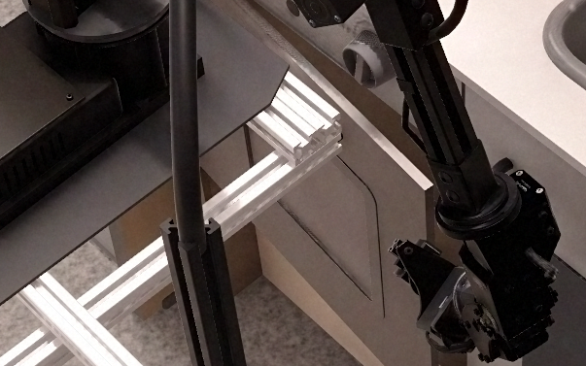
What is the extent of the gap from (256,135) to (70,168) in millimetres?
406

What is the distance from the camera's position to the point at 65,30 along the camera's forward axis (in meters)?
1.130

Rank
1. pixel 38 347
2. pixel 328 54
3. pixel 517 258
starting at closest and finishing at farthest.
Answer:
pixel 517 258
pixel 38 347
pixel 328 54

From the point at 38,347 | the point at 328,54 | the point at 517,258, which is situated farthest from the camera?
the point at 328,54

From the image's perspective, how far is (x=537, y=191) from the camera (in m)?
1.038

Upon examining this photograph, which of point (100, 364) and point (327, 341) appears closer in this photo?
point (100, 364)

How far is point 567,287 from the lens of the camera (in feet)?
4.239

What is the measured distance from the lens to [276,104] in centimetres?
120.3

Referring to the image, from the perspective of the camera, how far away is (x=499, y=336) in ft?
3.640

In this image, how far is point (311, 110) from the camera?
47.49 inches

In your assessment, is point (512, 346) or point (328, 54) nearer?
point (512, 346)

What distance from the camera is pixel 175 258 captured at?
2.793ft

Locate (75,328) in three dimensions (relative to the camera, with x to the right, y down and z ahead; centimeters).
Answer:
(-13.0, 8.7, 112.1)

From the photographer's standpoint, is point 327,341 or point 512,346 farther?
point 327,341

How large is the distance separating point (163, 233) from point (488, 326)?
30.3cm

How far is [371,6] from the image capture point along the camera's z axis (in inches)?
37.55

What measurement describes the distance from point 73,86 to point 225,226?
130mm

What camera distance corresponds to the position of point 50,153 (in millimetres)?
1146

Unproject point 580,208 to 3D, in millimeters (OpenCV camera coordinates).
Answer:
(185, 16, 1214)

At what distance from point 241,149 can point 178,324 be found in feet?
1.226

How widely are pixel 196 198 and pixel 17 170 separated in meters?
0.346

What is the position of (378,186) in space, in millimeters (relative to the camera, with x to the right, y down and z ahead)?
(63, 3, 1377)

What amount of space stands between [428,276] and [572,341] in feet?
0.644
